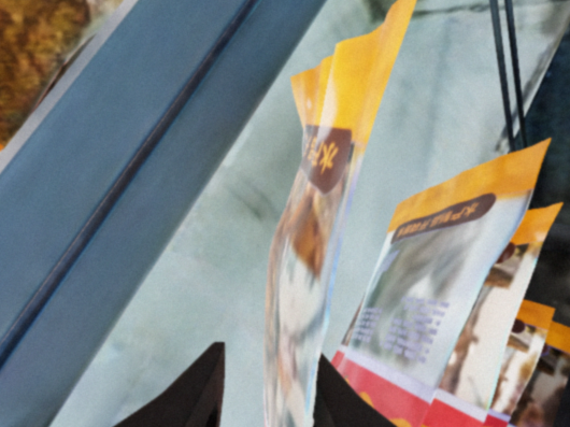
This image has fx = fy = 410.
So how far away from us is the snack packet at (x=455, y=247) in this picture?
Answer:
17.1 cm
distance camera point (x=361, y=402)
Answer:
7.5 cm
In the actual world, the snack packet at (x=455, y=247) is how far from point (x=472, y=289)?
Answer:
2.9 cm
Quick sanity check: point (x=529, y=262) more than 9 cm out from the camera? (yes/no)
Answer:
yes
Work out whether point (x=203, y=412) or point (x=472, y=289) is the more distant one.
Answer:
point (x=472, y=289)
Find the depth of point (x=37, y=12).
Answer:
21.6 cm
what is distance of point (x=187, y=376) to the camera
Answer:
8.4 cm
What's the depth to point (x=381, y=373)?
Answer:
16.7 cm
